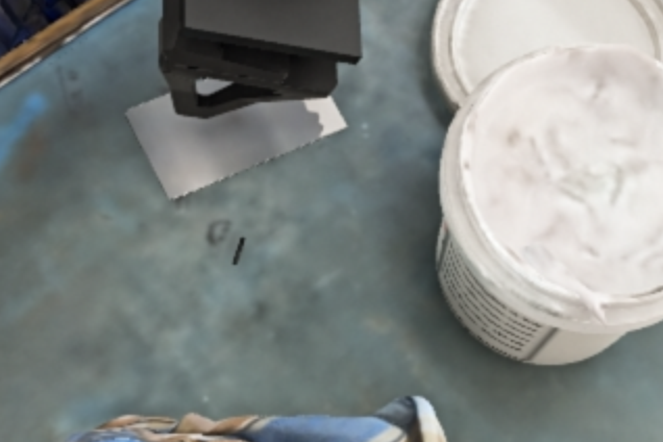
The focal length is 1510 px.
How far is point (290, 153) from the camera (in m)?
0.718
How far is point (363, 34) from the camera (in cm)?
74.9
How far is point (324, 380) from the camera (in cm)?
67.7
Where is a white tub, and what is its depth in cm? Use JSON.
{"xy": [576, 188], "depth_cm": 62.8}
